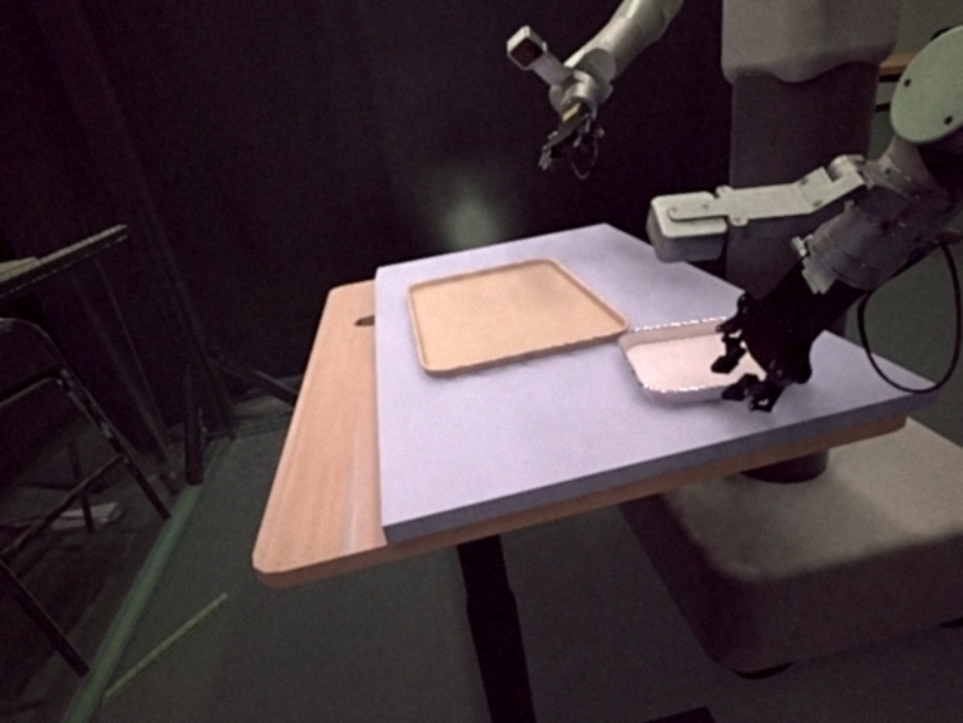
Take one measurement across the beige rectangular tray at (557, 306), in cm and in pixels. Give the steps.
Real size ≈ 26.5 cm
Edges: (414, 333), (600, 296)
Size in the image = sqrt((600 - 414)^2 + (333 - 296)^2) = 190 px
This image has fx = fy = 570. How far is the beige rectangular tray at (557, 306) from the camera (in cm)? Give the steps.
Distance = focal length * real size / size in the image = 570 * 26.5 / 190 = 79.5 cm
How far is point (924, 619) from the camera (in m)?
0.87
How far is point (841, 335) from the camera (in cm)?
83.8
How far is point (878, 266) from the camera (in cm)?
37.1
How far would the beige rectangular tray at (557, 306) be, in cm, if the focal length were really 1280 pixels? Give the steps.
Distance = focal length * real size / size in the image = 1280 * 26.5 / 190 = 178.5 cm
